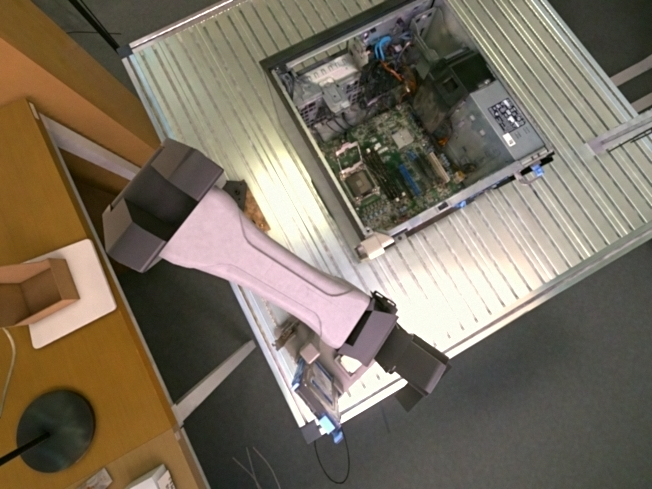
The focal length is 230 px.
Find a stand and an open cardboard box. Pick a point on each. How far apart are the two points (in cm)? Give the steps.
Stand: pixel (51, 417), depth ≈ 59.2 cm
Open cardboard box: pixel (35, 290), depth ≈ 64.4 cm
Gap across the image ≈ 34.2 cm
Depth gap = 64.4 − 59.2 = 5.2 cm
Straight-line distance = √(gap across the image² + depth gap²) = √(34.2² + 5.2²) = 34.6 cm
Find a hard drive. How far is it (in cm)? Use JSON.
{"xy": [328, 416], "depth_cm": 39.2}
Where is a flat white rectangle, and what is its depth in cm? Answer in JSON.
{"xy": [75, 318], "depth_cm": 63.4}
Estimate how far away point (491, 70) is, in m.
0.46
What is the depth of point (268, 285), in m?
0.19
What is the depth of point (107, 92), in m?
1.02
